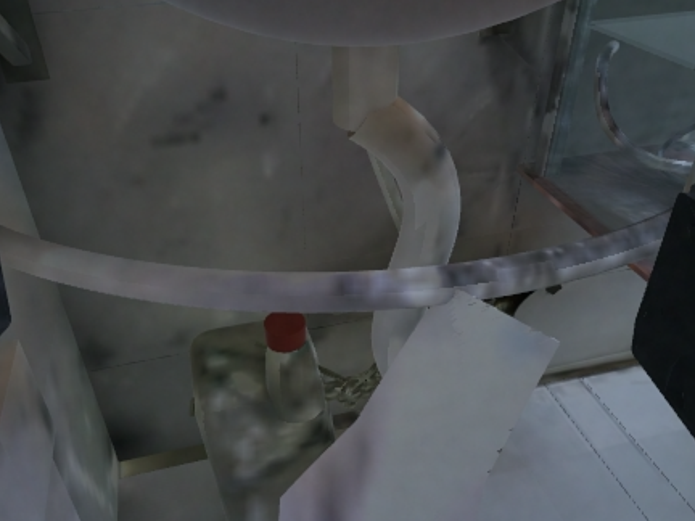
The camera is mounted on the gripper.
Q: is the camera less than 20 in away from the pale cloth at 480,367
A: yes
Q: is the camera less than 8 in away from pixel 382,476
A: no
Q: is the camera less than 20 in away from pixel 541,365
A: yes
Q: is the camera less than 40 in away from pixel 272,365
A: yes
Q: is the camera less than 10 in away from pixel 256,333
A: no
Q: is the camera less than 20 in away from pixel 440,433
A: yes
